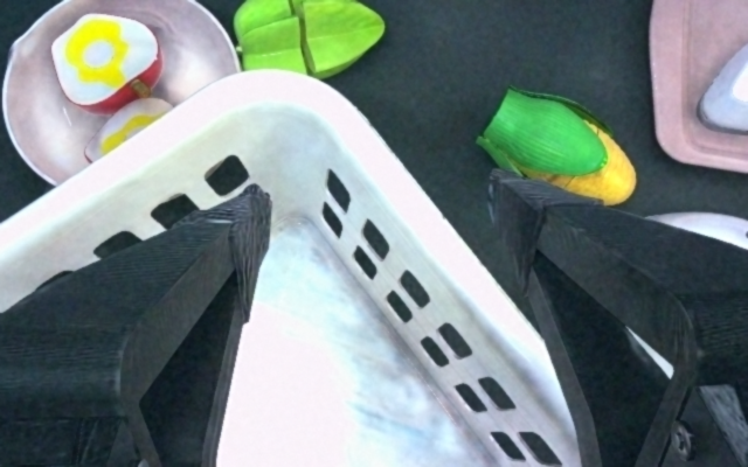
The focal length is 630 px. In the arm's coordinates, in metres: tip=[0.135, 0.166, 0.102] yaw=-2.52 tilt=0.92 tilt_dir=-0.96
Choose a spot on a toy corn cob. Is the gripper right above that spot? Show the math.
Toy corn cob: pixel (542, 144)
Going straight down, the gripper lands at: (371, 280)
Gap right in the picture ≈ 0.083 m
Gap up in the picture ≈ 0.060 m
Picture right, in the arm's axes = (cos(yaw), sin(yaw)) = (cos(-2.52), sin(-2.52)) = (-0.813, -0.582)
Picture up, in the arm's axes = (-sin(yaw), cos(yaw)) = (0.582, -0.813)
Move = gap right × picture right + gap up × picture up = 0.083 × (-0.813, -0.582) + 0.060 × (0.582, -0.813) = (-0.033, -0.097) m
Goal = tip + move = (0.135, 0.166) + (-0.033, -0.097) = (0.102, 0.069) m
Length of the move = √((-0.033)² + (-0.097)²) = 0.102 m
Lined up (within 0.02 m)? 0.102 ≥ 0.02, so no
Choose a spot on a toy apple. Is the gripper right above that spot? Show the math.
Toy apple: pixel (96, 43)
Going straight down, the gripper lands at: (371, 280)
Gap right in the picture ≈ -0.133 m
Gap up in the picture ≈ 0.127 m
Picture right, in the arm's axes = (cos(yaw), sin(yaw)) = (cos(-2.52), sin(-2.52)) = (-0.813, -0.582)
Picture up, in the arm's axes = (-sin(yaw), cos(yaw)) = (0.582, -0.813)
Move = gap right × picture right + gap up × picture up = -0.133 × (-0.813, -0.582) + 0.127 × (0.582, -0.813) = (0.182, -0.026) m
Goal = tip + move = (0.135, 0.166) + (0.182, -0.026) = (0.317, 0.140) m
Length of the move = √(0.182² + (-0.026)²) = 0.184 m
Lined up (within 0.02 m)? 0.184 ≥ 0.02, so no
